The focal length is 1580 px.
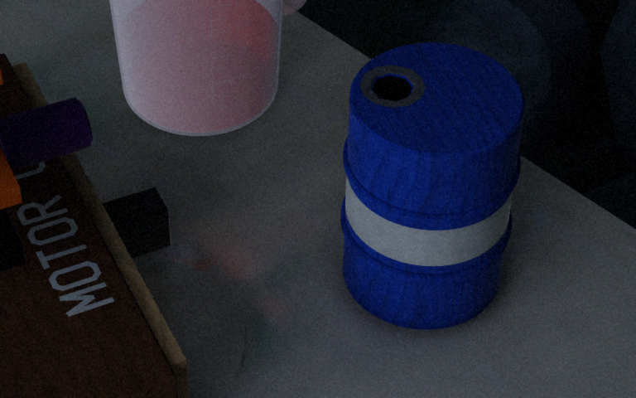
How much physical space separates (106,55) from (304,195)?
122 millimetres

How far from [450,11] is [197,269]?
0.30 meters

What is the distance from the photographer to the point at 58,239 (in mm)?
547

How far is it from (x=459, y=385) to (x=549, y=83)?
29.5cm

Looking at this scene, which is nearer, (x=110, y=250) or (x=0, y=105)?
(x=110, y=250)

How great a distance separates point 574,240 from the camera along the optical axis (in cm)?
61.5

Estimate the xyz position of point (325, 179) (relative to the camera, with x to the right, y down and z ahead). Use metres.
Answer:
(0.003, -0.008, 0.638)

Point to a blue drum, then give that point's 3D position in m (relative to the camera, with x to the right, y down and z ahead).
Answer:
(455, 220), at (0.047, 0.007, 0.539)

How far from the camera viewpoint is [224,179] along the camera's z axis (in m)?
0.64

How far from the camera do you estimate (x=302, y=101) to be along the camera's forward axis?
67.2cm

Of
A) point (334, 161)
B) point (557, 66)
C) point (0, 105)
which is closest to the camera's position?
point (0, 105)

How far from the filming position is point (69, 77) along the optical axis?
68.0 cm

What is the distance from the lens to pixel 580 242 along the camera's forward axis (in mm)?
615

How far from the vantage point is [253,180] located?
63.7 centimetres

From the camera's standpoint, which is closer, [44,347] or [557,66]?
[44,347]

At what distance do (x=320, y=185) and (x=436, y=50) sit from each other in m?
0.10

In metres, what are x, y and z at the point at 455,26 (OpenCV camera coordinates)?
(0.073, -0.092, 0.845)

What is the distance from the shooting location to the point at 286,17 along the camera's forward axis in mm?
712
